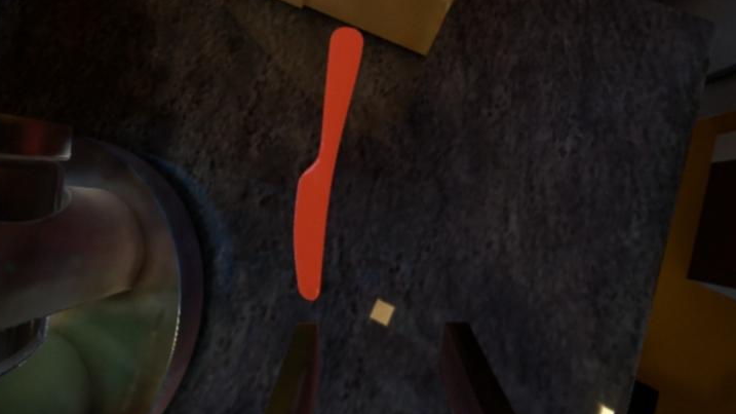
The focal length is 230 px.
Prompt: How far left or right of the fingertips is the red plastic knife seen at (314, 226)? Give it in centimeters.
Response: 3.5 centimeters to the left.

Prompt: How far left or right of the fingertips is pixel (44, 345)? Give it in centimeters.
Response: 14.8 centimeters to the left.

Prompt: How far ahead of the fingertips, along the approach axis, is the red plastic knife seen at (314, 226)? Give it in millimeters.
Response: 65 millimeters.

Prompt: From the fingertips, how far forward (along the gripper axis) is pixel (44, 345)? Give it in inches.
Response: 0.7 inches.

